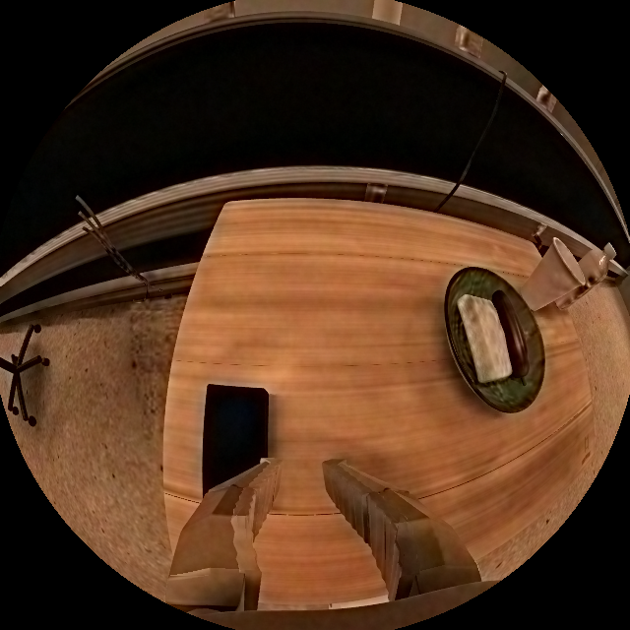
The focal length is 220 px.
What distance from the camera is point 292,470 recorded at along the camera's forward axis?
179 millimetres

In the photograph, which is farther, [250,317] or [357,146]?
[357,146]

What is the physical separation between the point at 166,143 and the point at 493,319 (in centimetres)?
76.9

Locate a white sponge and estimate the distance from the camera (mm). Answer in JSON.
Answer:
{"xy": [482, 315], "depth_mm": 218}

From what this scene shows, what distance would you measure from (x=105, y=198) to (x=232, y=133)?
0.474 m

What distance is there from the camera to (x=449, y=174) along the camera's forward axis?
54.0 cm

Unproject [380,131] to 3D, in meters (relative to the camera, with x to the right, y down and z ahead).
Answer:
(0.172, -0.481, 0.430)

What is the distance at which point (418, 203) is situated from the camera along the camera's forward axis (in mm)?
490

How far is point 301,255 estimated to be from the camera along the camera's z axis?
30.2 cm

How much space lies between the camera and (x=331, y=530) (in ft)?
0.486

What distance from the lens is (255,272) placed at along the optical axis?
11.23 inches

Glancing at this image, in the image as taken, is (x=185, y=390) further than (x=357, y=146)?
No

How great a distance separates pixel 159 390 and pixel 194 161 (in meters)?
0.718

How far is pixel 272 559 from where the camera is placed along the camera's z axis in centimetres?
12.6

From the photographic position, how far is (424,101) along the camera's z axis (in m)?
0.334

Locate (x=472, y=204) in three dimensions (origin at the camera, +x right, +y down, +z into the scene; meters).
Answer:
(0.459, -0.322, 0.480)

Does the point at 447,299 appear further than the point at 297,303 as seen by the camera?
No

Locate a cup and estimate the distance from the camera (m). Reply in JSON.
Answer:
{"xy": [562, 263], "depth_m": 0.187}

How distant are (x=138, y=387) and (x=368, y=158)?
3.462 ft
